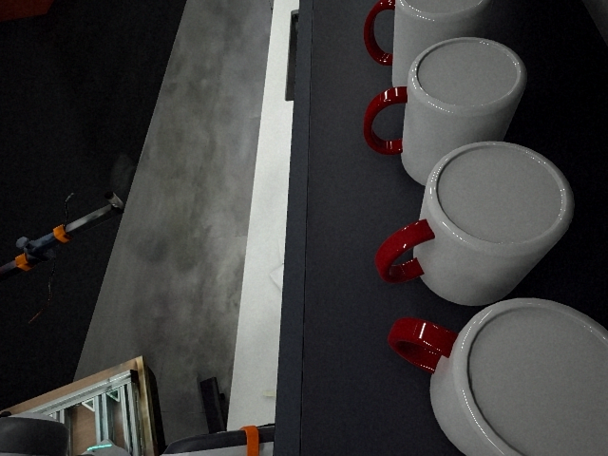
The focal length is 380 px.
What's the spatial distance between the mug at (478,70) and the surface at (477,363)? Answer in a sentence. It comes to 20.6 centimetres.
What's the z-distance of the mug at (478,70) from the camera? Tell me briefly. About 27.3 centimetres from the camera.
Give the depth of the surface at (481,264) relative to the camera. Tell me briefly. About 22.2 centimetres.
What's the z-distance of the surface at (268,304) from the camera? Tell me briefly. Somewhere near 102.1 centimetres.
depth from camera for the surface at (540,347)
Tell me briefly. Around 18.1 centimetres.
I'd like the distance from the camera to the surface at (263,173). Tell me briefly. About 124.3 centimetres.
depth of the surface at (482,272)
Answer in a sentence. It's 23.0 centimetres away.
